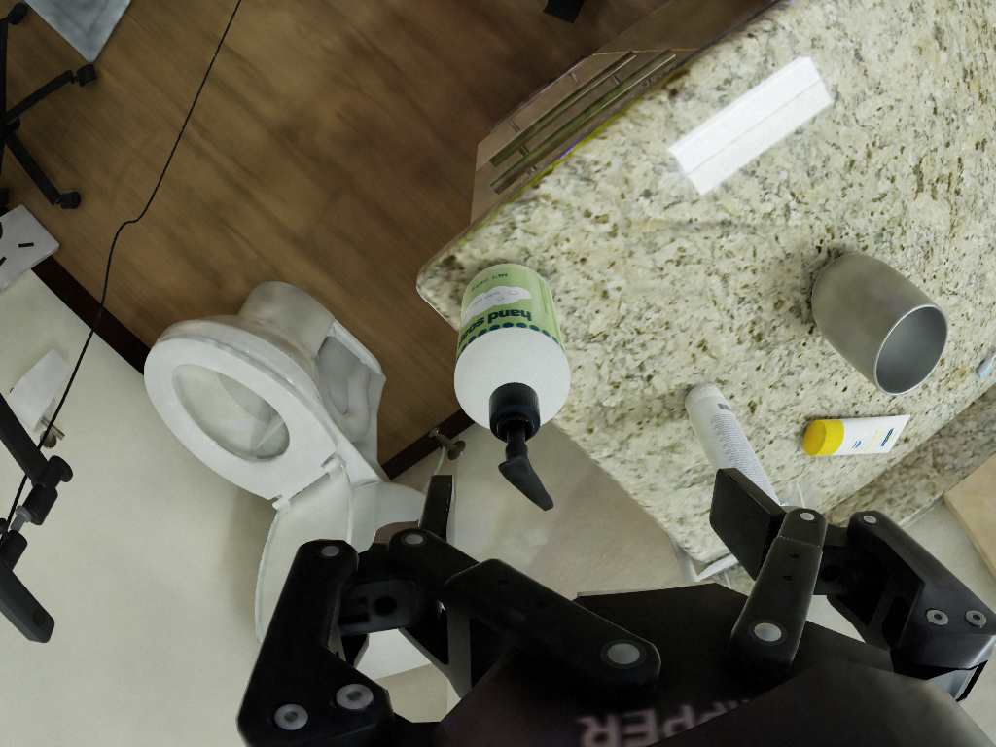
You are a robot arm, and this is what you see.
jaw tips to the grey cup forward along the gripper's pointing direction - 13.7 cm
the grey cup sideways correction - right 24.4 cm
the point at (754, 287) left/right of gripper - right
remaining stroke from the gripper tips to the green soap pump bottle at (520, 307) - 14.4 cm
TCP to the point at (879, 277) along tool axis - 14.7 cm
